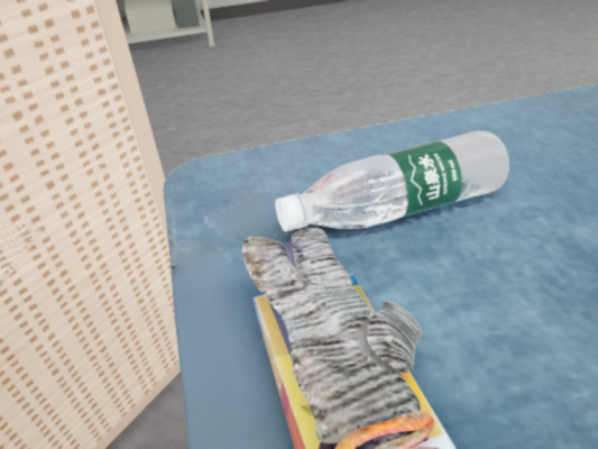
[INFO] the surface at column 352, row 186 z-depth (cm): 42.1
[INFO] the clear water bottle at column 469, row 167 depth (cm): 44.5
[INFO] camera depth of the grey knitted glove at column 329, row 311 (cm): 30.5
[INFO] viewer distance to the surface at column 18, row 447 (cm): 82.4
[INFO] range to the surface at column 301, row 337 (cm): 29.5
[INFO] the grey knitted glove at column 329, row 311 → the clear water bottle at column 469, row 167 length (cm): 22.7
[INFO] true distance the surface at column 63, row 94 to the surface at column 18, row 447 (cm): 61.5
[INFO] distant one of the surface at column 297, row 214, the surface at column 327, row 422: surface at column 297, row 214
